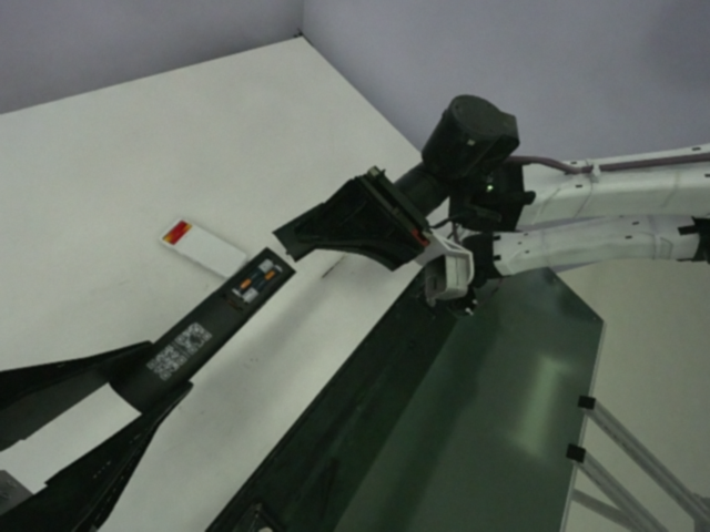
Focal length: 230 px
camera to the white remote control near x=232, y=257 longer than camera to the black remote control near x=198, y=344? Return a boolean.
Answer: true
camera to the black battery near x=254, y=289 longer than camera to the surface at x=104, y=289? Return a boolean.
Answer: false
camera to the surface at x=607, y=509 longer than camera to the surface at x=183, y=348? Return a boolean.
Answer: true
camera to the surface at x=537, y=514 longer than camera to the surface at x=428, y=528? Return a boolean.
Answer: true
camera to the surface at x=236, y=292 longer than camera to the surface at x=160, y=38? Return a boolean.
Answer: false
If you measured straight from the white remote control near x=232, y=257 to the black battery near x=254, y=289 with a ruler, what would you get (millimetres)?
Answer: 226 mm
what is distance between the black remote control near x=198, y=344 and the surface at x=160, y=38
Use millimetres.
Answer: 669 mm
